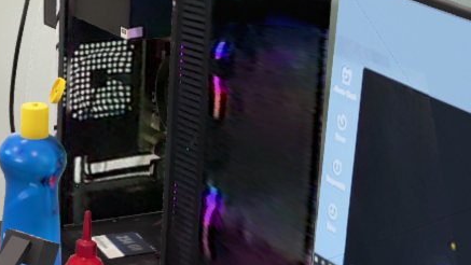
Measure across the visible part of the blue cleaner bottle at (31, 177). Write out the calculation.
True span ≈ 5.3 cm
Opposite edges: (4, 177), (60, 177)
Span in the image = 60 − 4 = 56 px
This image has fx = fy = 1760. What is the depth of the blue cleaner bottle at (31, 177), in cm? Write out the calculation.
Depth = focal length × true span ÷ span in the image = 1760 × 5.3 ÷ 56 = 166.6 cm
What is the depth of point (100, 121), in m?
2.017
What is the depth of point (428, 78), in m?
1.506
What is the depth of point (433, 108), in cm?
150.1
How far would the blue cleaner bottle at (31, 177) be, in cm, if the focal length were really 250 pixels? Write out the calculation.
Depth = focal length × true span ÷ span in the image = 250 × 5.3 ÷ 56 = 23.7 cm
